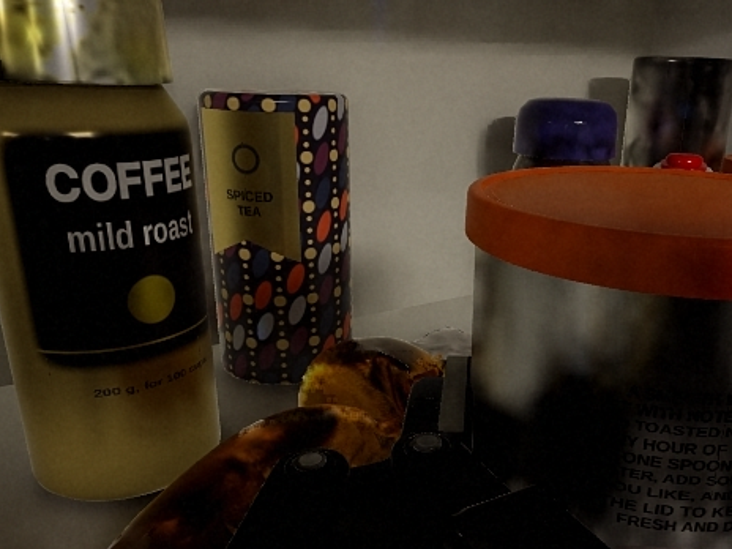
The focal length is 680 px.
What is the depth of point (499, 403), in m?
0.121
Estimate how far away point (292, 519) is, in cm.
9.4
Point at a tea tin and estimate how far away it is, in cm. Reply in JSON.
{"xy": [264, 152], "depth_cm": 32.0}
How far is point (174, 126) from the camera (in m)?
0.242
